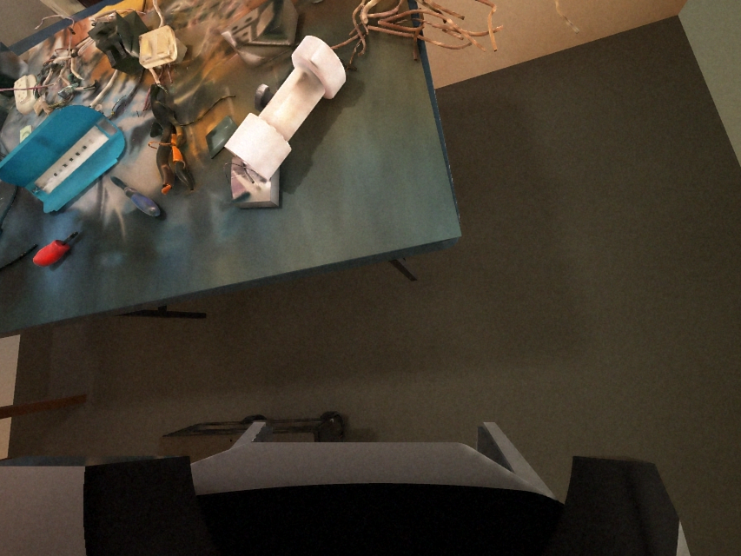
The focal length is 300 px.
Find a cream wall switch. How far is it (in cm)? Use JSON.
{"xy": [157, 43], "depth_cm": 54.5}
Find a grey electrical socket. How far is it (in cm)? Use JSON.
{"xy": [261, 34], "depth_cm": 47.7}
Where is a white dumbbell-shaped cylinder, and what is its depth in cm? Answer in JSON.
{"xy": [257, 142], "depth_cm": 39.8}
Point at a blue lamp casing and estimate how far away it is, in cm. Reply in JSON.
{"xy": [76, 136], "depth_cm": 57.3}
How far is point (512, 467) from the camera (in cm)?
8.2
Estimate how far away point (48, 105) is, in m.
0.644
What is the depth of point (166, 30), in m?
0.539
